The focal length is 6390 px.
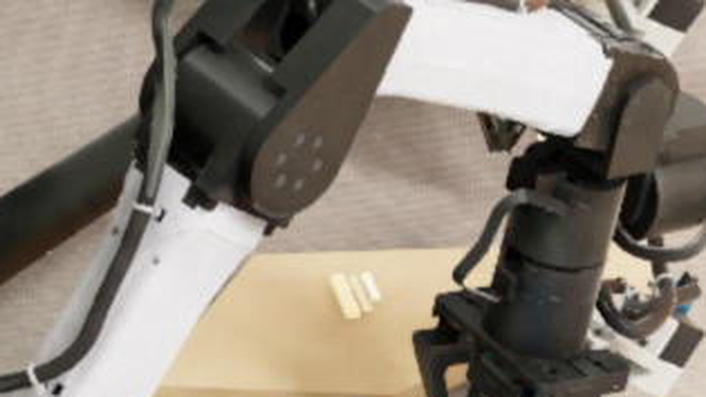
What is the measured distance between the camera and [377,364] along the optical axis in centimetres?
359.9

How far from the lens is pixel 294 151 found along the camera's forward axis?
317.8 cm

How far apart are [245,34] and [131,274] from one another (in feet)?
0.460

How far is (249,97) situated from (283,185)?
1.85 inches

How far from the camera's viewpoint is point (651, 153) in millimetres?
3377

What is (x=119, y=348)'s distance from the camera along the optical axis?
319.5 cm

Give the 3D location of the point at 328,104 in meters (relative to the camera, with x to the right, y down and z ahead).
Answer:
(-0.012, -0.047, 3.178)

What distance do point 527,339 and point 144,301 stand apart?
0.304m

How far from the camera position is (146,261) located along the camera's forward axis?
319.2 cm

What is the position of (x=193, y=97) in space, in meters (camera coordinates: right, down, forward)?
(-0.080, -0.050, 3.193)

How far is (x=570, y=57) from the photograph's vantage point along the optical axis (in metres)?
3.312

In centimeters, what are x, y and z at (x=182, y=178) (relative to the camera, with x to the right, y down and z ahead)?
(-8.5, -1.0, 318.9)

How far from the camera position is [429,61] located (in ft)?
10.639

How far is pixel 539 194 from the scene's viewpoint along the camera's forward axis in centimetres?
337.3

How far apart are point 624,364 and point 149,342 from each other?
343 mm

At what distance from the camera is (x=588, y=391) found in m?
3.421
